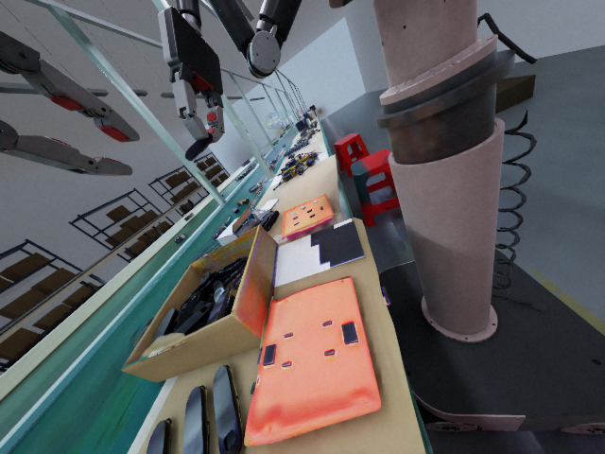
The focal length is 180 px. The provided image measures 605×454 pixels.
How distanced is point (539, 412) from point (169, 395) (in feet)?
2.52

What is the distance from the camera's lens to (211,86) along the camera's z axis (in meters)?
0.48

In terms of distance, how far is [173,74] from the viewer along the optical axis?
40.9cm

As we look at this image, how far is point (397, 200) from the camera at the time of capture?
1.33 m

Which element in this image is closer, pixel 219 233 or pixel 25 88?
pixel 219 233

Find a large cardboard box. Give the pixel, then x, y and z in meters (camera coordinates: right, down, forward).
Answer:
(255,292), at (-0.080, 0.112, 0.298)

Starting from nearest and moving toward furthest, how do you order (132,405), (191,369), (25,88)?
(191,369), (132,405), (25,88)

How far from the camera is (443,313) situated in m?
0.51

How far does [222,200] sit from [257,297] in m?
1.22

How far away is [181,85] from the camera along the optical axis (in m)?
0.41

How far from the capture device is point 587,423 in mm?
403

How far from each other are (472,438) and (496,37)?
3.245 ft

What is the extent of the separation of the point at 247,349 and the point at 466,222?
1.395 ft

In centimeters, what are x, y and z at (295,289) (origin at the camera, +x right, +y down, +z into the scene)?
(-1.3, 11.7, 32.6)

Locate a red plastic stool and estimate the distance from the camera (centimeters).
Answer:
[363, 166], 134.6 centimeters

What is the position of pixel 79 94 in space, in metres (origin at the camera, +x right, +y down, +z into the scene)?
(-0.330, -0.197, 0.259)

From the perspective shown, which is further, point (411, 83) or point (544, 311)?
point (544, 311)

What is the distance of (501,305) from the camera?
1.808 ft

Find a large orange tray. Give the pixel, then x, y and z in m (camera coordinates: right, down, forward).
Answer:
(314, 374), at (0.013, 0.164, 0.196)

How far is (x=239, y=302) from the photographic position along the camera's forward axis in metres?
0.26
